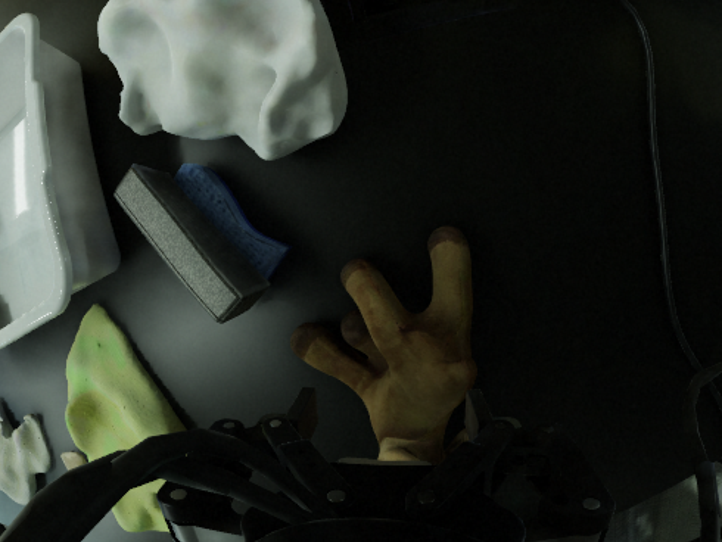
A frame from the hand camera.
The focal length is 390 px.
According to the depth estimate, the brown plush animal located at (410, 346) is 23.3cm from the camera.
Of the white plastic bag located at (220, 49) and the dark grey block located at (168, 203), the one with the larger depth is the dark grey block.
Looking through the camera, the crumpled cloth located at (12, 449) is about 37.4cm away.
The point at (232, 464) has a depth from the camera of 14.6cm.
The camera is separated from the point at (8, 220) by 33.7cm.
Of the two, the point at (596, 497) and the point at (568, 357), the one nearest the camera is the point at (596, 497).
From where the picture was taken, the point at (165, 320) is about 33.1cm away.
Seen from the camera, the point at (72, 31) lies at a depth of 30.0cm.
